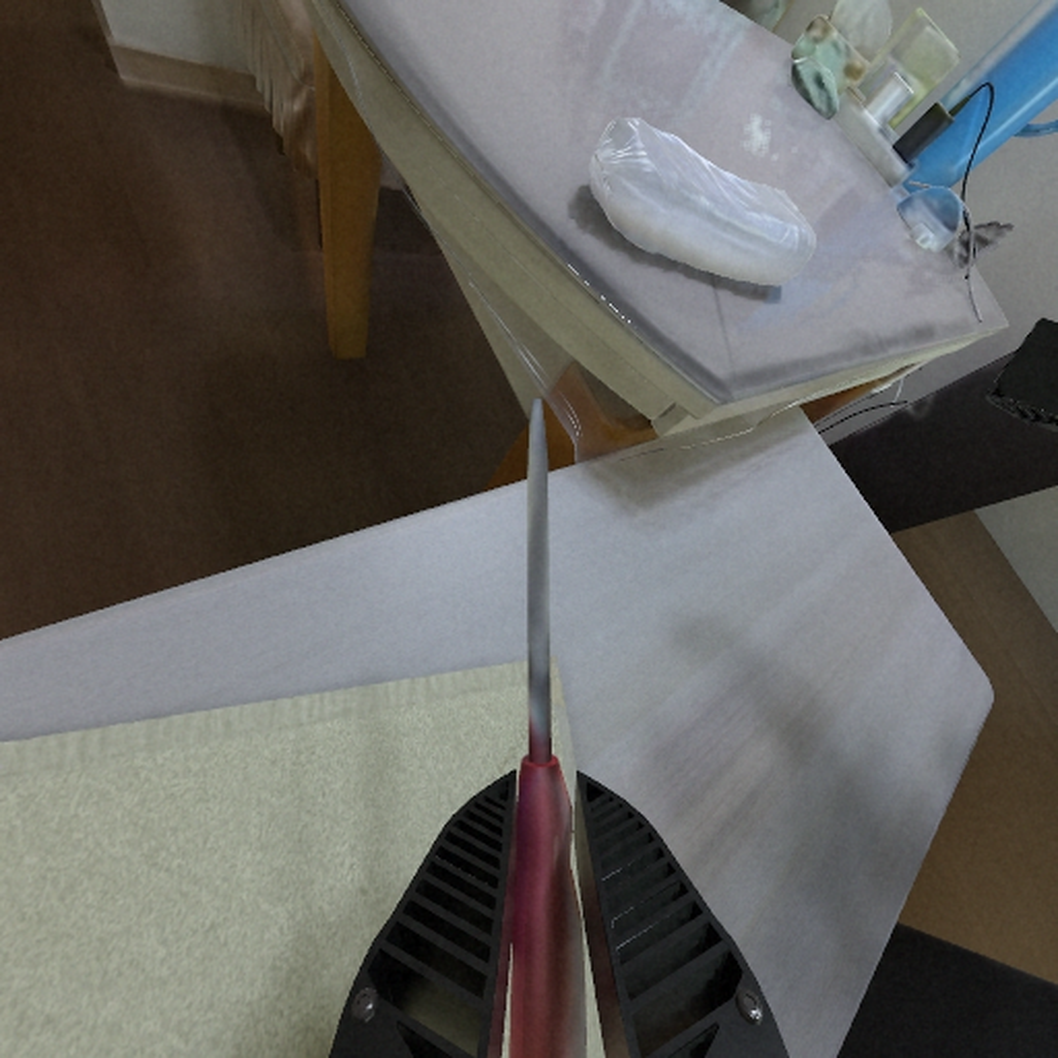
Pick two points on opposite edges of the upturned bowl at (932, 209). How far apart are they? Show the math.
Actual size: about 9.3 cm
Edges: (913, 192), (954, 233)
Size in pixels = sqrt((954 - 913)^2 + (233 - 192)^2) = 58 px
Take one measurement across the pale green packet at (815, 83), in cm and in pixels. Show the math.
Actual size: about 10.5 cm
Edges: (793, 61), (838, 107)
Size in pixels = sqrt((838 - 793)^2 + (107 - 61)^2) = 64 px
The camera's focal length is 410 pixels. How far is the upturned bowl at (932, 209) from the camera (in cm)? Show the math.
Depth = focal length * actual size / size in pixels = 410 * 9.3 / 58 = 65.7 cm
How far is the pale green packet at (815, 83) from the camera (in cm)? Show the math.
Depth = focal length * actual size / size in pixels = 410 * 10.5 / 64 = 67.3 cm
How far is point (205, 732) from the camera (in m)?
0.175
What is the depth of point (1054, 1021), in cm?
25.4
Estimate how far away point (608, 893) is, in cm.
7.7
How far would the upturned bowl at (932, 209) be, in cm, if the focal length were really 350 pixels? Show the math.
Depth = focal length * actual size / size in pixels = 350 * 9.3 / 58 = 56.1 cm
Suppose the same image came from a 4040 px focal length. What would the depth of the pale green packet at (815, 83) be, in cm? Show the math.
Depth = focal length * actual size / size in pixels = 4040 * 10.5 / 64 = 662.8 cm
